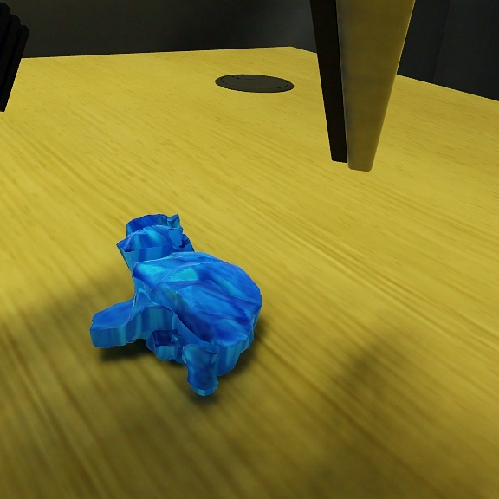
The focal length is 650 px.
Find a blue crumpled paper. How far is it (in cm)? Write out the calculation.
Location: (175, 310)
Opposite edges: (132, 278), (253, 334)
Size in the image = sqrt((253 - 132)**2 + (334 - 278)**2) = 133 px
Physical size ~ 3.5 cm
Depth = focal length * physical size / size in the image = 650 * 3.5 / 133 = 17.1 cm
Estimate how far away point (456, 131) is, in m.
0.39
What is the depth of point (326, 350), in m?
0.17
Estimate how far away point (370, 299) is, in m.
0.20
